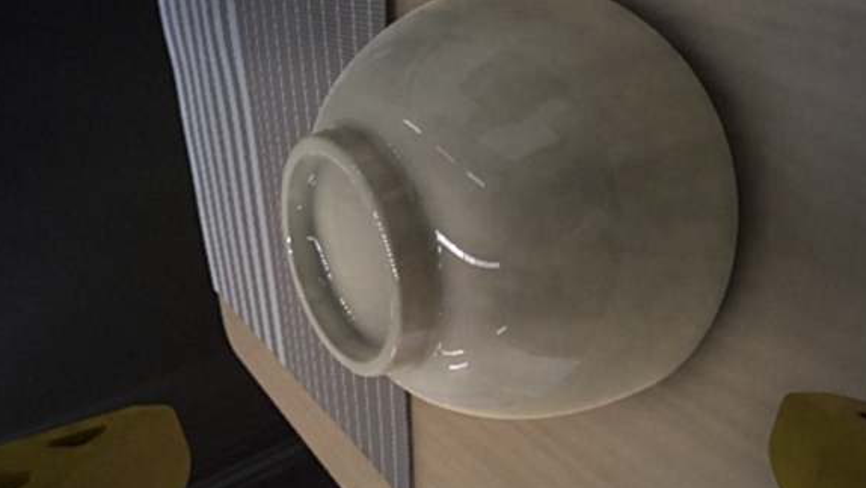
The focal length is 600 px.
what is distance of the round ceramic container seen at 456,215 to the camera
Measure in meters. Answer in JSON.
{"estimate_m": 0.114}
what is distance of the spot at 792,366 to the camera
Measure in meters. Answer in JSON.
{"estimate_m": 0.127}
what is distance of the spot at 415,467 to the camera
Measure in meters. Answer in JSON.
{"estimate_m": 0.291}
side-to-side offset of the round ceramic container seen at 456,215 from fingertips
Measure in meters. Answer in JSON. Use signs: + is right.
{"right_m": -0.003}
